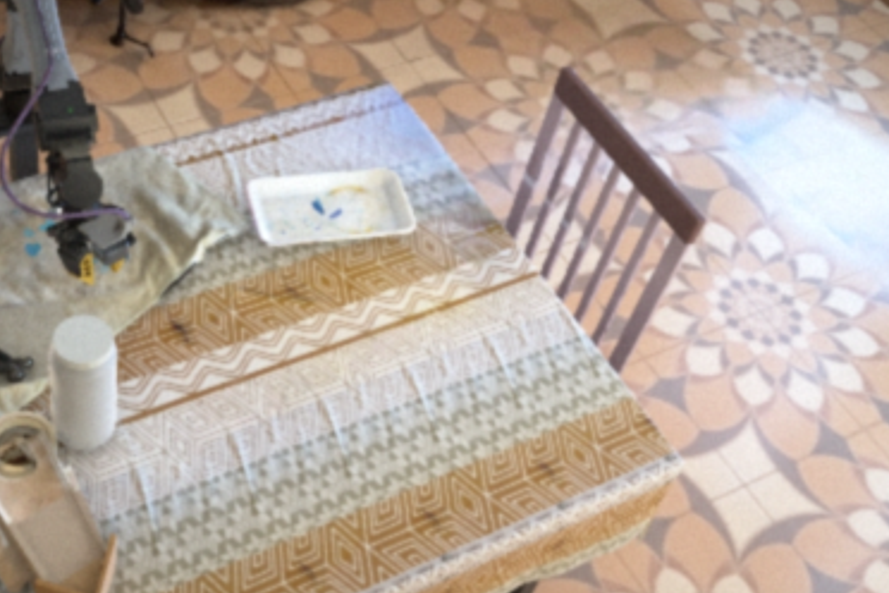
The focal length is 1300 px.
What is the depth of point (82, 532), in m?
1.697
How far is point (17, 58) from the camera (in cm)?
207.7
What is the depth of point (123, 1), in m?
3.363
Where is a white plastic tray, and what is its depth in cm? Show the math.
Position in the image: (283, 221)
Opposite edges: (251, 213), (408, 200)
Apparent size = √((408 − 251)² + (213 − 200)²) = 158 px
Actual size ≈ 27.3 cm
Distance = focal length × actual size ÷ apparent size = 1300 × 27.3 ÷ 158 = 224.6 cm
